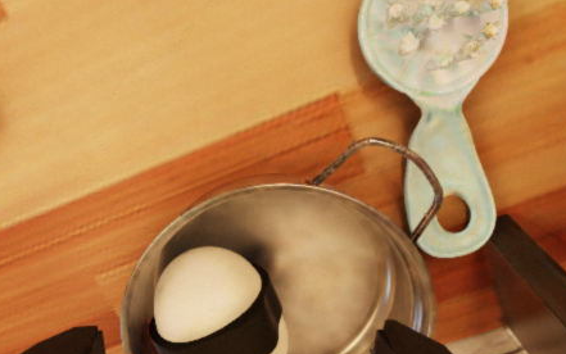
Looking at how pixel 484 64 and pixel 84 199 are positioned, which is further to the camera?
pixel 84 199

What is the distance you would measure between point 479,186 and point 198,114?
0.307ft

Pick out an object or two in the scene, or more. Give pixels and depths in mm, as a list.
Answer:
- light green brush (431, 35): 149 mm

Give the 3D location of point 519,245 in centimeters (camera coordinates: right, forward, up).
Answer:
(7.3, 16.7, -2.2)

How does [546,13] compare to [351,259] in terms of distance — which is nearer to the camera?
[546,13]

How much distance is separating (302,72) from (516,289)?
0.10 metres

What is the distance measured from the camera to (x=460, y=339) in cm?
20.0

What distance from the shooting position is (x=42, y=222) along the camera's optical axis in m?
0.18

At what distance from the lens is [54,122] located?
0.541 ft

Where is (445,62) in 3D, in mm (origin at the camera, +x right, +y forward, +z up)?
(41, 136, 29)

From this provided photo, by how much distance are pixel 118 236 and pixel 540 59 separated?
148 millimetres

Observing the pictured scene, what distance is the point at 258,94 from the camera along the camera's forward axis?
16.5 cm

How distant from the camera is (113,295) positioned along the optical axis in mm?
187

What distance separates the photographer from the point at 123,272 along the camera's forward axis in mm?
184

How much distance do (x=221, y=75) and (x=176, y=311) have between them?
0.242 feet

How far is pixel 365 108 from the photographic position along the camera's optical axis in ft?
0.55

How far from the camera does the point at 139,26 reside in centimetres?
15.7
